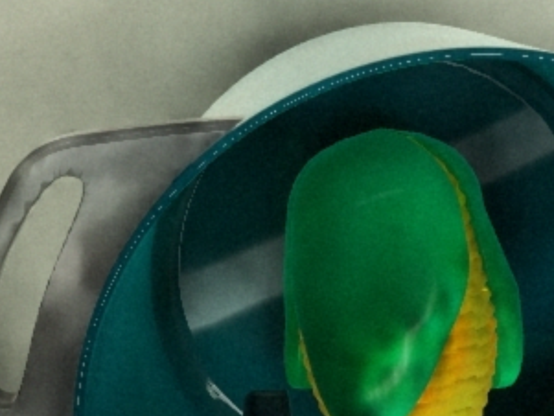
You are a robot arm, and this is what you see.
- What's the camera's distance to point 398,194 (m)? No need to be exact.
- Point 398,194 sits about 0.18 m away.
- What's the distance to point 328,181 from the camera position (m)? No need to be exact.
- It's roughly 0.19 m from the lens.
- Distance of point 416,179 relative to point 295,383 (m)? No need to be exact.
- ~0.06 m
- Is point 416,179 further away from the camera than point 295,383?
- no
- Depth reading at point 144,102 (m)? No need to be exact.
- That's 0.22 m.
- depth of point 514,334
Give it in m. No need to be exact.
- Around 0.20 m.
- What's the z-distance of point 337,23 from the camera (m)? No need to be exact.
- 0.22 m.
